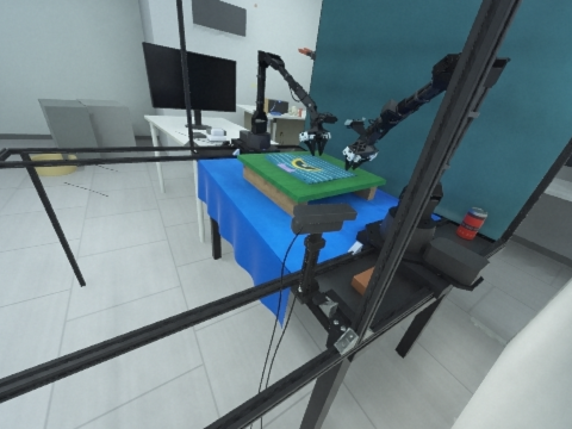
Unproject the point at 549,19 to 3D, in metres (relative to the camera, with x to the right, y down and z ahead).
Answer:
(0.709, -0.520, 0.570)

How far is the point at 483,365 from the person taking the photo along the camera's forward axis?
111.8 cm

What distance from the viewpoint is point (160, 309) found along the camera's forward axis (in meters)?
1.232

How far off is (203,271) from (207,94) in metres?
1.310

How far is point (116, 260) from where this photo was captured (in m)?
1.502

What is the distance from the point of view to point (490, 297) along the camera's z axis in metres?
1.545

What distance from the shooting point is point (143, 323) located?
115.6cm

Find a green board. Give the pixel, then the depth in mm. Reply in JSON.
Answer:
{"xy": [272, 179], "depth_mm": 770}

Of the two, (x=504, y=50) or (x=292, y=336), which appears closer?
(x=504, y=50)

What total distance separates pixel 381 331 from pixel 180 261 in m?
1.435

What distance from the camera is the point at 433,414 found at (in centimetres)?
92.2

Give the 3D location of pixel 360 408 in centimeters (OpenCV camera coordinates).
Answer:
(31.3, 80.2, 92.1)

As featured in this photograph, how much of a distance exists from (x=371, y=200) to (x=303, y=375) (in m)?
0.767

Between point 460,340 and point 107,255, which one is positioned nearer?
point 460,340

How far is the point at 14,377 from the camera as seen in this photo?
298 millimetres

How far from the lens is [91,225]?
178.0 centimetres

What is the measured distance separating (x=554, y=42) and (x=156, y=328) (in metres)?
1.143

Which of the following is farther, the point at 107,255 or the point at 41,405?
the point at 107,255
